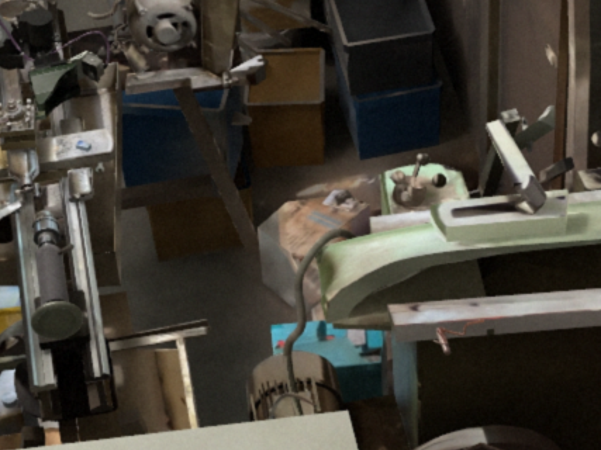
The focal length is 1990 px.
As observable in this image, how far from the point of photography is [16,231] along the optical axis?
4048mm

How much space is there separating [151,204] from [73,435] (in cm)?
141.4

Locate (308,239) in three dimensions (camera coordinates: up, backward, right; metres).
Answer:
(-0.039, -5.270, 0.022)

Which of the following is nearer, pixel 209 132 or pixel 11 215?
pixel 11 215

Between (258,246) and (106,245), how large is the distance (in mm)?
1285

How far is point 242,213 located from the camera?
5384 mm

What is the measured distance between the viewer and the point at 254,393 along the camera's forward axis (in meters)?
4.323

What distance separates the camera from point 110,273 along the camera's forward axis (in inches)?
164.80

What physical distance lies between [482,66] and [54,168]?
1415 mm

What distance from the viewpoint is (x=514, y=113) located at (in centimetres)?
412.1

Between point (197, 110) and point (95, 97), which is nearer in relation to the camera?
point (95, 97)

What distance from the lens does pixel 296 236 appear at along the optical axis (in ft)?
17.321

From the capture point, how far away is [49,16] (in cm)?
420.3

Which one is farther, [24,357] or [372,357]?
[372,357]

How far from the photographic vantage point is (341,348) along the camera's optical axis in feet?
15.742

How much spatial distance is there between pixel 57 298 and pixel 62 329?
6.0 centimetres

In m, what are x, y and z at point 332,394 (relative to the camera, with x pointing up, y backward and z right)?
(-0.369, -4.321, 0.070)

